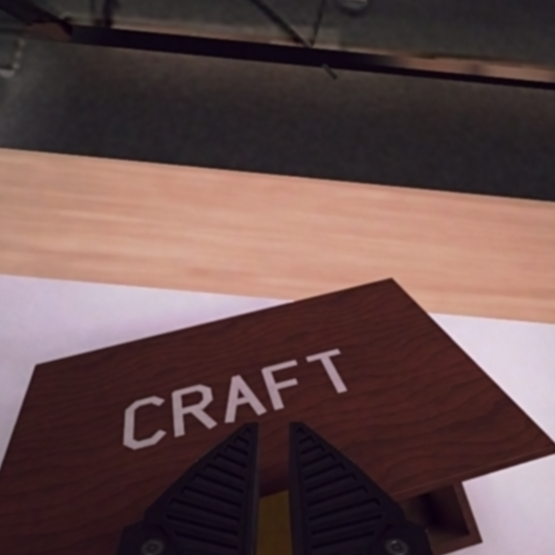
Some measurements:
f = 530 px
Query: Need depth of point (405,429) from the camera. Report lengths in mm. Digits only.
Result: 194
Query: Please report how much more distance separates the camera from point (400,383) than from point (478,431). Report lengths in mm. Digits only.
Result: 28
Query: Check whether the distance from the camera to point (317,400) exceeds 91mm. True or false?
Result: True
